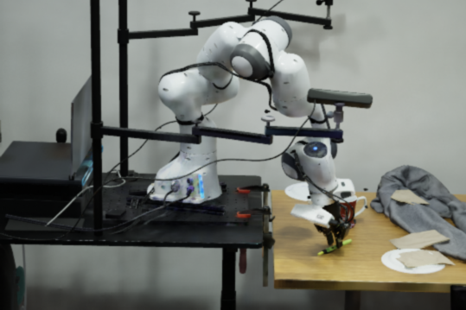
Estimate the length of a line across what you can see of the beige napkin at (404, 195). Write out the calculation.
Physical size ≈ 10.4 cm
Edge pixels: (393, 193), (425, 200)
Size in the image = √((425 − 393)² + (200 − 193)²) = 33 px
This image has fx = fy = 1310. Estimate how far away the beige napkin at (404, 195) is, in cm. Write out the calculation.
Distance = focal length × physical size ÷ size in the image = 1310 × 10.4 ÷ 33 = 412.8 cm
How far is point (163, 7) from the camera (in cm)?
435.6
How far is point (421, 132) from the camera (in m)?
4.521
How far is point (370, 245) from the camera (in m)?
3.975
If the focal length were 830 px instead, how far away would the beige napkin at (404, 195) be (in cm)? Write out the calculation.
Distance = focal length × physical size ÷ size in the image = 830 × 10.4 ÷ 33 = 261.6 cm
